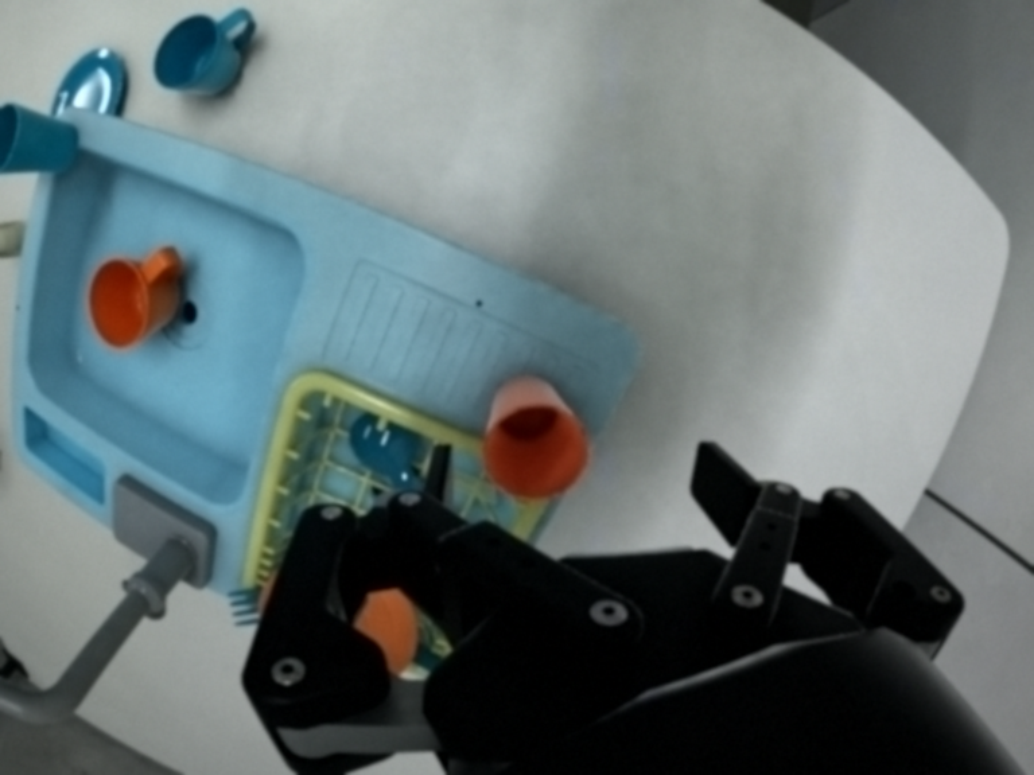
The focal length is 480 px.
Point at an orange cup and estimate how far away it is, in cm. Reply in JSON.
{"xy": [547, 466], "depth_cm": 20.5}
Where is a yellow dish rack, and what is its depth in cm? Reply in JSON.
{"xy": [387, 409], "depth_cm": 22.3}
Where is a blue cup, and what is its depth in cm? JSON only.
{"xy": [201, 46], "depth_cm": 22.3}
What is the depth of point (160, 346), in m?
0.26
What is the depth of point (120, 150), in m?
0.18
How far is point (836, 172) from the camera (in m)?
0.28
